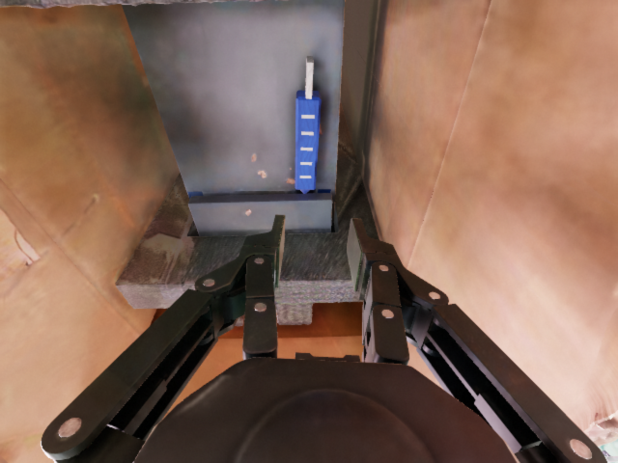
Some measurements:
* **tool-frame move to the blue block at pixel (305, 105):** 0.7 centimetres left, 5.4 centimetres up, 12.0 centimetres forward.
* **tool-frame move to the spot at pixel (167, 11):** 11.0 centimetres left, 11.9 centimetres up, 12.4 centimetres forward.
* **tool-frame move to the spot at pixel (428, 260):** 7.9 centimetres right, 3.7 centimetres down, 2.5 centimetres forward.
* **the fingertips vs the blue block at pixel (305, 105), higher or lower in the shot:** Lower.
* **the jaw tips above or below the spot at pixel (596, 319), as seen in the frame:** Above.
